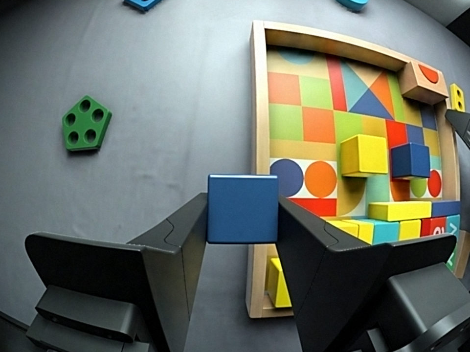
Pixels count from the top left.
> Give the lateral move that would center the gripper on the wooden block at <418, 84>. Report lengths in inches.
right 7.2 in
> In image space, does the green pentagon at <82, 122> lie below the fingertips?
no
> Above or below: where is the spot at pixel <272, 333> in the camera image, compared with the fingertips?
below
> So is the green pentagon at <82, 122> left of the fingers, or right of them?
left
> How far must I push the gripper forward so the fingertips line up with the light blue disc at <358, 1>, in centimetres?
15.4 cm
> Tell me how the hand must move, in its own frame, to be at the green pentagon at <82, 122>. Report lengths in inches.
left 5.1 in, up 1.2 in and forward 3.3 in
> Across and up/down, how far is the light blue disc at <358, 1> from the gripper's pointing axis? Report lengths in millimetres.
right 153 mm and up 175 mm
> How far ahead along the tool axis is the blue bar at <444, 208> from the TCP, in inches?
1.0 in
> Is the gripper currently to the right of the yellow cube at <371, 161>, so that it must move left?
no
